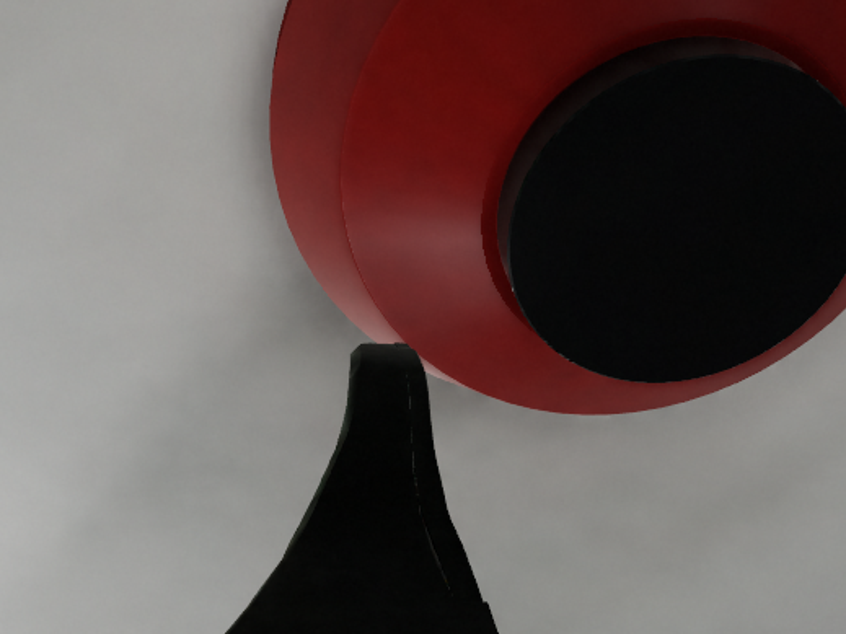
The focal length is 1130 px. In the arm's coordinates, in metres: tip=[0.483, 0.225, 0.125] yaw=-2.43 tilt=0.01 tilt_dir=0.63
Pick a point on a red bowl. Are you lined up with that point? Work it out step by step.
Red bowl: pixel (615, 167)
Going straight down, the gripper lands at: (594, 285)
Error right in the picture ≈ 0.001 m
Error up in the picture ≈ 0.016 m
Picture right, in the arm's axes = (cos(yaw), sin(yaw)) = (cos(-2.43), sin(-2.43)) = (-0.757, -0.653)
Picture up, in the arm's axes = (-sin(yaw), cos(yaw)) = (0.653, -0.757)
Move = error right · picture right + error up · picture up = 0.001 · (-0.757, -0.653) + 0.016 · (0.653, -0.757) = (0.010, -0.013) m
Target = tip + move = (0.483, 0.225) + (0.010, -0.013) = (0.493, 0.212) m
Length of the move = √(0.010² + (-0.013)²) = 0.016 m
Lined up (within 0.02 m)? 0.016 < 0.02, so yes
